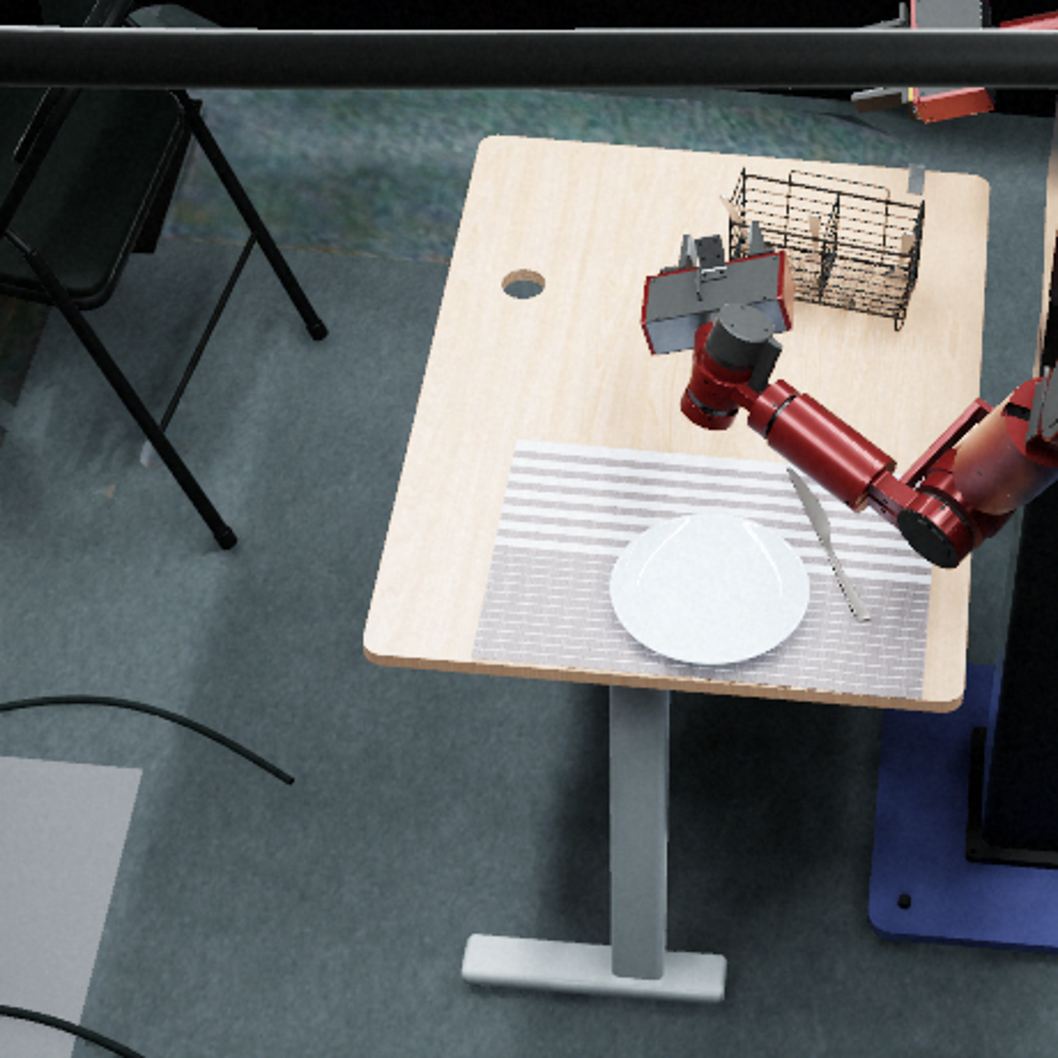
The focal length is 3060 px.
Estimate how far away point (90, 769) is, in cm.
369.9
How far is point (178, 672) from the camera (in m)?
3.814
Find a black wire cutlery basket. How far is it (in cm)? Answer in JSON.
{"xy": [829, 256], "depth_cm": 343.1}
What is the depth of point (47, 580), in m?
3.908
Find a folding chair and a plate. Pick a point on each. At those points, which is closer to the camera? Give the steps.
Folding chair: at (74, 203), depth ≈ 382.3 cm
Plate: at (658, 599), depth ≈ 308.4 cm
Depths: 308.4 < 382.3
Closer to the camera: plate
